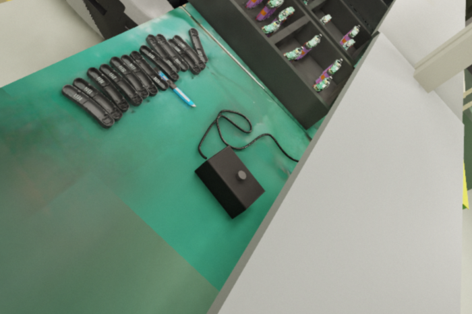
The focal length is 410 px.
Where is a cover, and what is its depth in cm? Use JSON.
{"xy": [143, 77], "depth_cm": 99.3}
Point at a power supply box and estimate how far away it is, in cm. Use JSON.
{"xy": [234, 196], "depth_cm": 91.1}
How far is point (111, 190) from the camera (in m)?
0.796
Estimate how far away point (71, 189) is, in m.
0.747
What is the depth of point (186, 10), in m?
1.250
